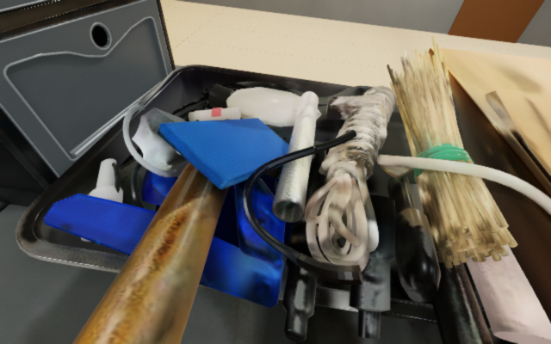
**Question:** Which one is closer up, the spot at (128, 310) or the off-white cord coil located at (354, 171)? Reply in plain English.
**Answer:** That would be the spot at (128, 310).

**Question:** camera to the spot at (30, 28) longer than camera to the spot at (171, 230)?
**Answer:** yes

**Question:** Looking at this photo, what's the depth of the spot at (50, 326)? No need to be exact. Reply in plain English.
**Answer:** Roughly 7 inches.

